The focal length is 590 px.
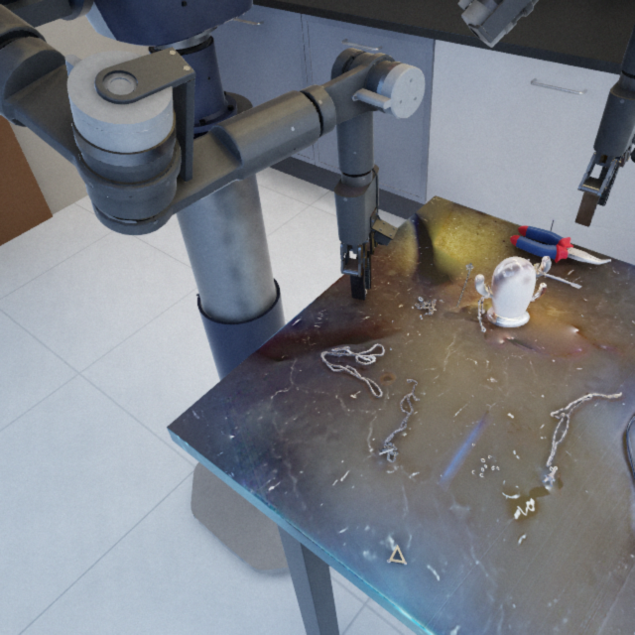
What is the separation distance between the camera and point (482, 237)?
1.043 m

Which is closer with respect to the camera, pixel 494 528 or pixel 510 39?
pixel 494 528

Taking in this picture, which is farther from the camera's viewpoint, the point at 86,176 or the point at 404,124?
the point at 404,124

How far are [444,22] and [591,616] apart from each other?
1.915m

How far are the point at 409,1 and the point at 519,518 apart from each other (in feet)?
6.744

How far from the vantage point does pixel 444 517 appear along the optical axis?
26.68 inches

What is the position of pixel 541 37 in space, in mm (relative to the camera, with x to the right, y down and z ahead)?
(693, -869, 1832)

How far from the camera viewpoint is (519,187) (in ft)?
6.975

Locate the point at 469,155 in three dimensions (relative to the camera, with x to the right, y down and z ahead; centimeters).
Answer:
(56.3, -60.0, 218.5)

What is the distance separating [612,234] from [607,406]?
1.431 metres

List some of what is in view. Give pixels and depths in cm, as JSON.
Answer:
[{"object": "silver necklace", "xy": [553, 453], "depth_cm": 72.3}, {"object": "silver chain", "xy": [384, 448], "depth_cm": 73.2}, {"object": "bent nose pliers", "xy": [556, 247], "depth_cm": 96.8}]

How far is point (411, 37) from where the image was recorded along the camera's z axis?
2.047m

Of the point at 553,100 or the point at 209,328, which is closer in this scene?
the point at 209,328

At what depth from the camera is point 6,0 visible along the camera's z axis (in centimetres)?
67.6

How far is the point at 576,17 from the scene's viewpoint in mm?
1928

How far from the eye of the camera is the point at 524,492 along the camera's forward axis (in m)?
0.692

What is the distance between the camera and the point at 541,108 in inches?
75.01

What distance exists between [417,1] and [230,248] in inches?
62.56
